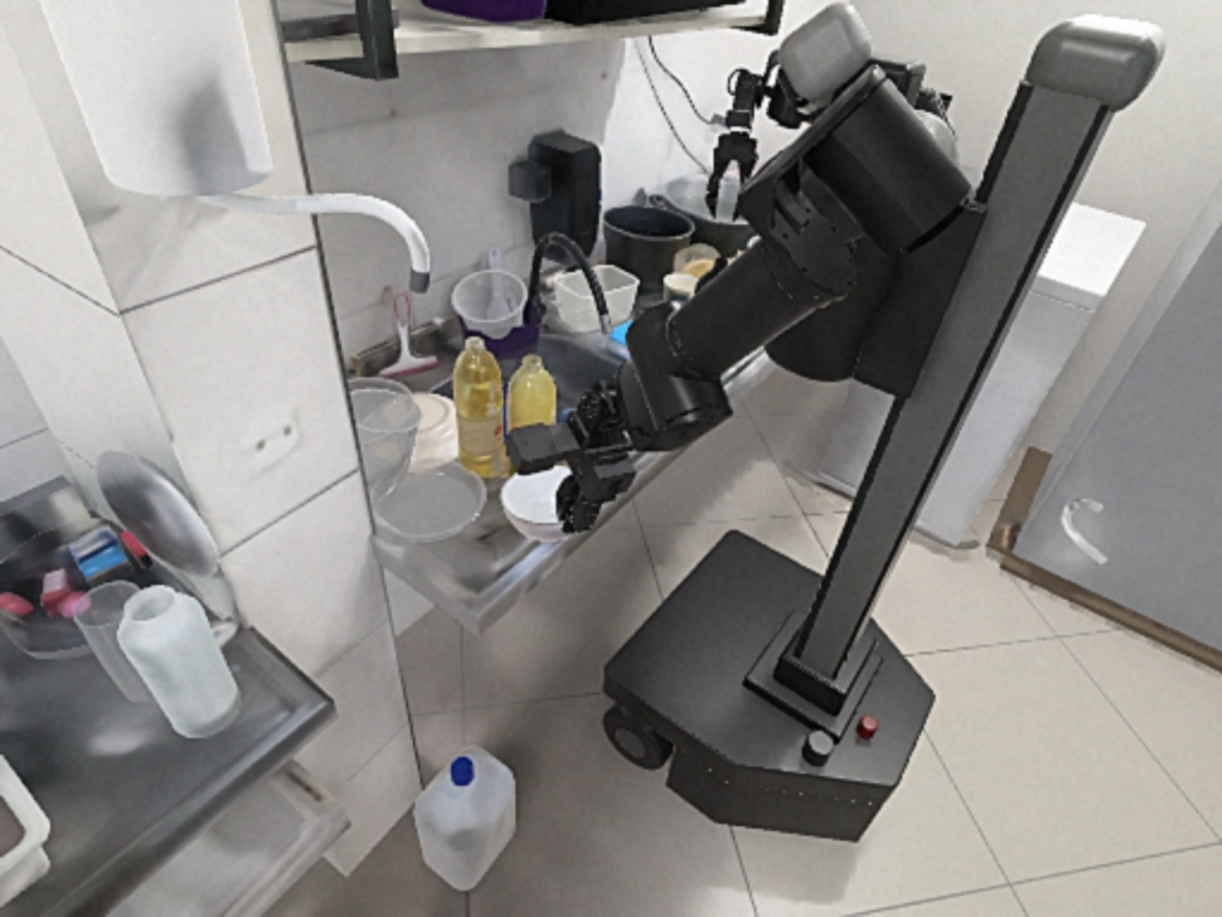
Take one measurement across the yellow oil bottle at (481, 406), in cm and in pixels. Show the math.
True size ≈ 7.1 cm
Edges: (456, 408), (503, 406)
Apparent size = √((503 - 456)² + (408 - 406)²) = 47 px
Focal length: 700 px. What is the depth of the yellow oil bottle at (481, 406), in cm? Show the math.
Distance from the camera = focal length · true size / apparent size = 700 · 7.1 / 47 = 105.7 cm
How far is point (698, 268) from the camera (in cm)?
164.7
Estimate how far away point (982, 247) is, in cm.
86.1
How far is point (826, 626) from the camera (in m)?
1.325
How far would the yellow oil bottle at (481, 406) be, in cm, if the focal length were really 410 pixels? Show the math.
Distance from the camera = focal length · true size / apparent size = 410 · 7.1 / 47 = 61.9 cm
